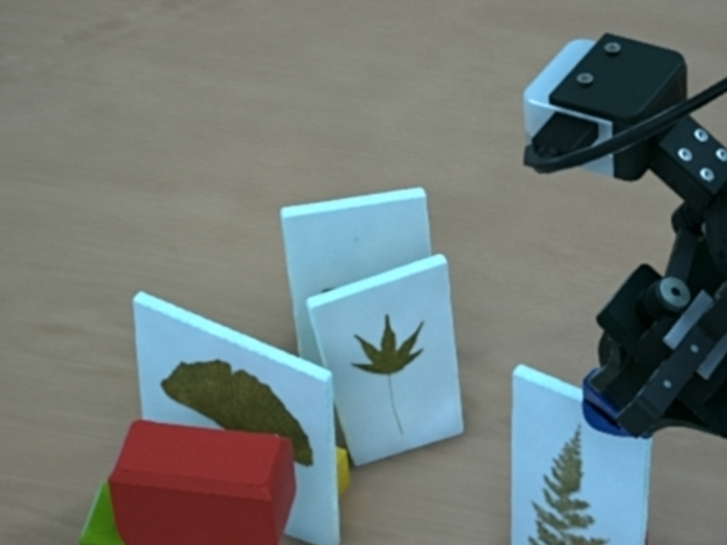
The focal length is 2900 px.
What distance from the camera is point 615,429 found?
41.11 inches

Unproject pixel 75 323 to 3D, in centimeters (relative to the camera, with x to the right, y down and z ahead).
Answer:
(-12.8, 2.3, 129.4)

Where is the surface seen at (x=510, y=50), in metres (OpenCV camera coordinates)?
(0.072, -0.108, 1.417)

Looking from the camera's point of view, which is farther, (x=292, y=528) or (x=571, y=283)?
(x=571, y=283)

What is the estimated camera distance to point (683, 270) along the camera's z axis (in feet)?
3.222

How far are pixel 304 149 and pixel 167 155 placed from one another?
2.57 inches

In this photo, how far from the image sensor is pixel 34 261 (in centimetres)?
132.6

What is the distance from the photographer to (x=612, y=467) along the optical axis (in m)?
1.091

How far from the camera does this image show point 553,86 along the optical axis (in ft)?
3.232

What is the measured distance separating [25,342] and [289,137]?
0.575ft

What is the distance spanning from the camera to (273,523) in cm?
108.5

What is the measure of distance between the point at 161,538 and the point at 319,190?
28.7 cm

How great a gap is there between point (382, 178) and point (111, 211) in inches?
5.00

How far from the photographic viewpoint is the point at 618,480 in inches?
43.06

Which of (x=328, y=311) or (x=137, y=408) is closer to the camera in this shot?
(x=328, y=311)

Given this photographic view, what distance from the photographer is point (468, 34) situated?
142.9 cm

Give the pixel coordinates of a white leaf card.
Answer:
(363, 329)
